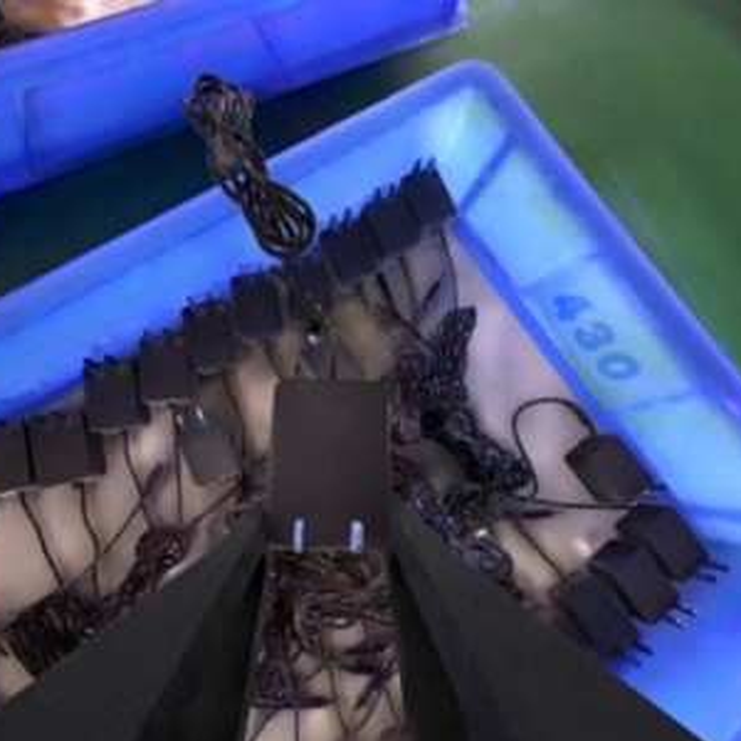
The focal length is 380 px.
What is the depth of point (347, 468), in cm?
10.0
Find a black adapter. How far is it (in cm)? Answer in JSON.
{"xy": [680, 552], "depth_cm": 27.4}
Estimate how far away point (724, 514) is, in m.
0.28
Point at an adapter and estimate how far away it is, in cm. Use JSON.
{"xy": [349, 453], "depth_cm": 10.2}
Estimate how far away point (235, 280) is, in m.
0.28
